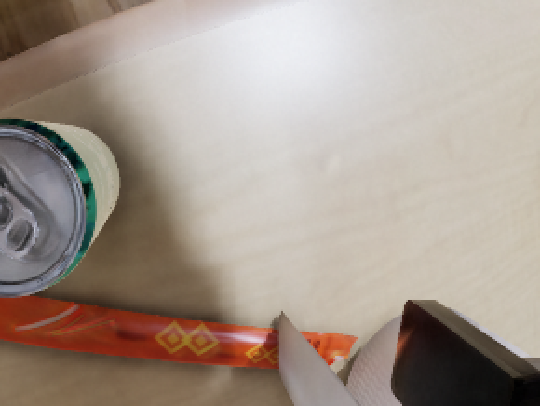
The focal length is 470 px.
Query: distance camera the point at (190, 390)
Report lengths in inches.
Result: 10.0in or so.
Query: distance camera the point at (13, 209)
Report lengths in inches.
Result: 4.7in or so.
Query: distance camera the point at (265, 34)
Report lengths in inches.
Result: 9.2in or so.
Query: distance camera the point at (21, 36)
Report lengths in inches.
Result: 33.8in or so.
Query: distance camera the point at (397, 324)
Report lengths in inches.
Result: 10.5in or so.
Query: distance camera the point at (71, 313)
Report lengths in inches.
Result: 8.8in or so.
